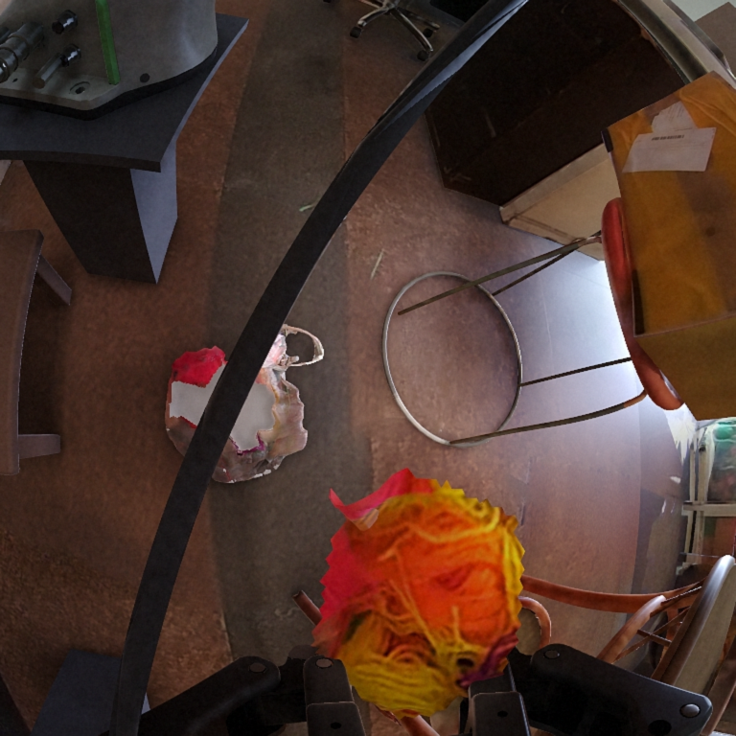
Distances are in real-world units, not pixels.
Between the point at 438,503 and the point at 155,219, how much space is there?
48.3 cm

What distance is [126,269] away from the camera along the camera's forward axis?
0.446 m

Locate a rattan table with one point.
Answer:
[709,588]

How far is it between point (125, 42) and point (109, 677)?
747 mm

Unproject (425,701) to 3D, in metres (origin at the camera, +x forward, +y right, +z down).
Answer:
(0.065, 0.015, 0.088)

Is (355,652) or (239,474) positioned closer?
(355,652)

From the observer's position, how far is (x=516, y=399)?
2.584 feet

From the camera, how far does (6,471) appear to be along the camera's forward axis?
0.235 meters

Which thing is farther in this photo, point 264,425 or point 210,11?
point 264,425

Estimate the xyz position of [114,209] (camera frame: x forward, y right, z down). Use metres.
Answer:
(0.298, -0.276, -0.173)

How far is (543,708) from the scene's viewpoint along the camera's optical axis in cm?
6.3

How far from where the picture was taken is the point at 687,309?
218 millimetres

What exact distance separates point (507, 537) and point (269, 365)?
17.25 inches

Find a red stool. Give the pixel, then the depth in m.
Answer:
[660,389], 0.306 m

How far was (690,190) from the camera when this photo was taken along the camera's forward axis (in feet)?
0.749

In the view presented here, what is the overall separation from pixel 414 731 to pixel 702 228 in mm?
553

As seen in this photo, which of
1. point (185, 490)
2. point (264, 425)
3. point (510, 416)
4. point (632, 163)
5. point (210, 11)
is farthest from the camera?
point (510, 416)

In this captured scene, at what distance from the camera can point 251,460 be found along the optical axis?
510mm

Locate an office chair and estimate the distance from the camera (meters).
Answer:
(391, 9), 0.786 meters

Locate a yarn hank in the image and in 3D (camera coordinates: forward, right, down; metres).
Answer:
(430, 608), at (0.076, 0.016, 0.060)

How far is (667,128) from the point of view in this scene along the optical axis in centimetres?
26.3
